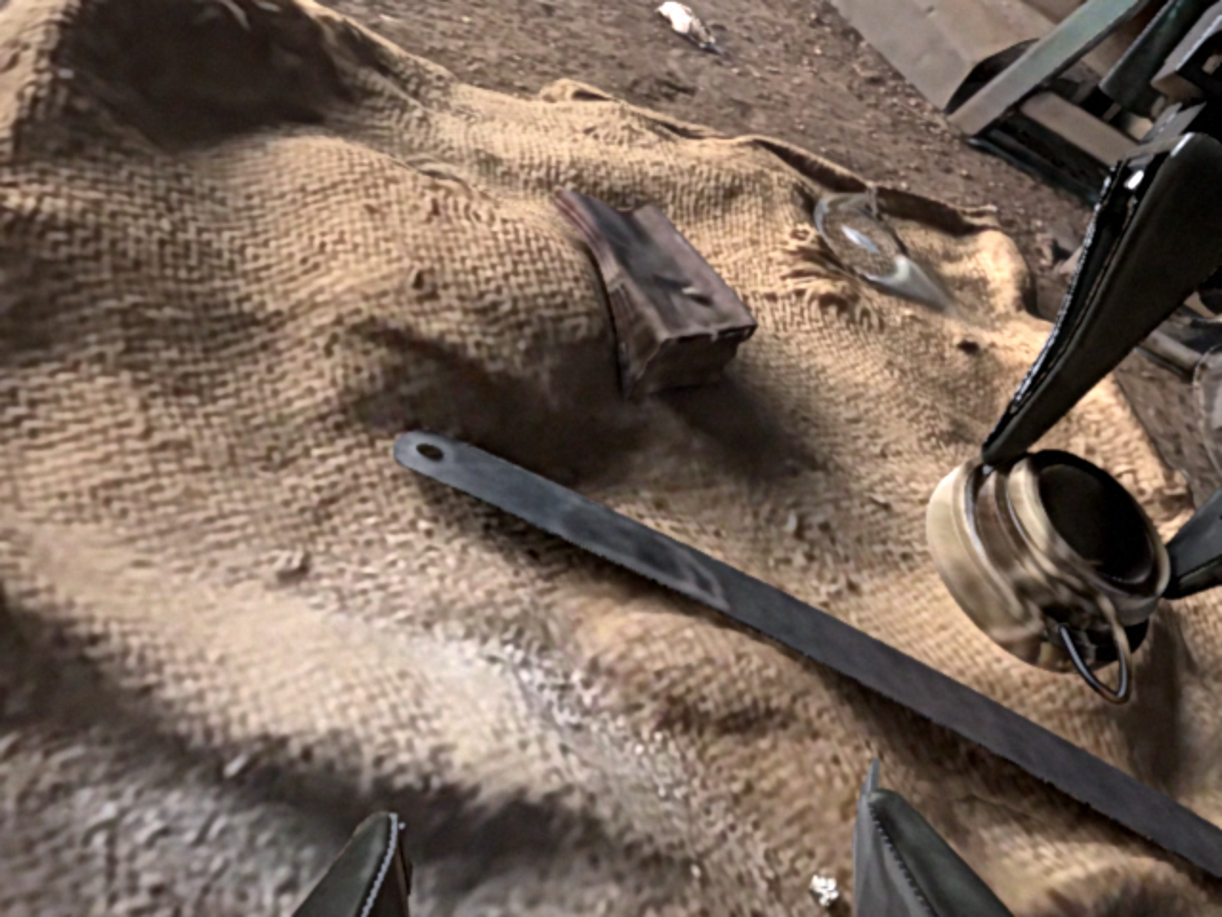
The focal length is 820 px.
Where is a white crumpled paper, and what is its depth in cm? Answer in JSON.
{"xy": [682, 14], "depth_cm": 61.3}
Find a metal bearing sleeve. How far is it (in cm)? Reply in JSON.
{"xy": [1045, 593], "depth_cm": 17.6}
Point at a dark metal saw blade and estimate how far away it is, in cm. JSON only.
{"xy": [506, 488], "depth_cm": 26.2}
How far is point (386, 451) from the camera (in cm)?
26.6
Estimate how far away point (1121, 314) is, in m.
0.157
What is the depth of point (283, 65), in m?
0.341
